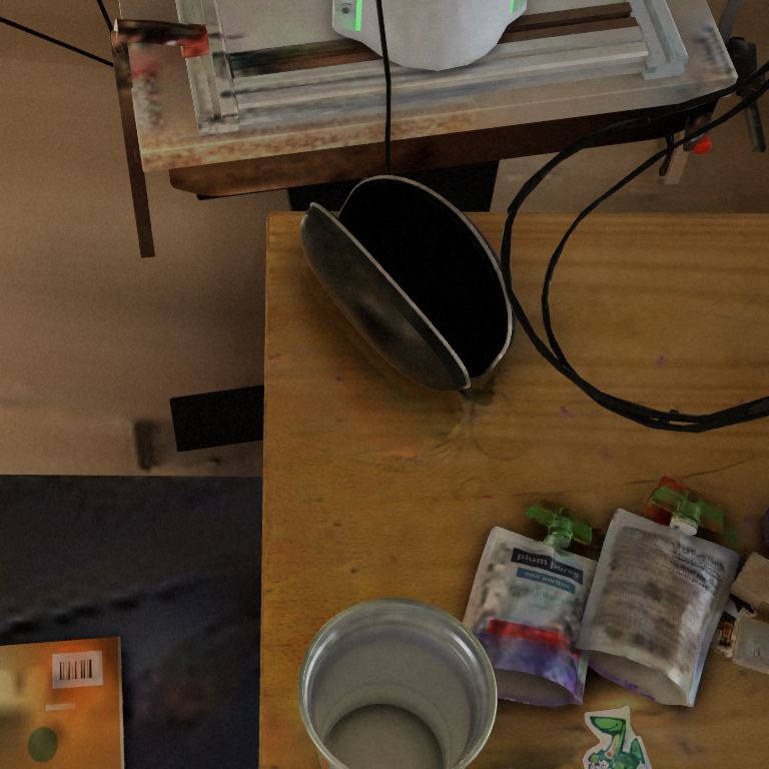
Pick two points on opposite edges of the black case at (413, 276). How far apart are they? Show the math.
Real size ≈ 10.0 cm
Edges: (353, 325), (476, 227)
Apparent size = √((476 − 353)² + (325 − 227)²) = 157 px
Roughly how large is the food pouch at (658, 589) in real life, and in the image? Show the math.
Real size ≈ 10.7 cm
Edges: (627, 687), (681, 521)
Apparent size = √((681 − 627)² + (687 − 521)²) = 175 px
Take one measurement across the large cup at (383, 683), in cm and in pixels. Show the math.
Real size ≈ 9.8 cm
Edges: (297, 683), (496, 683)
Apparent size = 496 − 297 = 199 px
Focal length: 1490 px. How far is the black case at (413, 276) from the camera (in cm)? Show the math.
Depth = focal length × real size ÷ apparent size = 1490 × 10.0 ÷ 157 = 94.9 cm
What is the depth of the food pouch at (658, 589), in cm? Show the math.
Depth = focal length × real size ÷ apparent size = 1490 × 10.7 ÷ 175 = 91.1 cm
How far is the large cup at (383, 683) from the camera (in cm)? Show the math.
Depth = focal length × real size ÷ apparent size = 1490 × 9.8 ÷ 199 = 73.4 cm
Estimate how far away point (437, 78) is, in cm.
139.3
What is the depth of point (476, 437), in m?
0.947
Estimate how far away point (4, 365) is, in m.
2.081
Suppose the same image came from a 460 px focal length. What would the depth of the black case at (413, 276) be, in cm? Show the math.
Depth = focal length × real size ÷ apparent size = 460 × 10.0 ÷ 157 = 29.3 cm
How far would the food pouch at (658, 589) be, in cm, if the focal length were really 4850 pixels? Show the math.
Depth = focal length × real size ÷ apparent size = 4850 × 10.7 ÷ 175 = 296.5 cm
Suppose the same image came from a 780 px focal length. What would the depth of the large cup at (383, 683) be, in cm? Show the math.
Depth = focal length × real size ÷ apparent size = 780 × 9.8 ÷ 199 = 38.4 cm
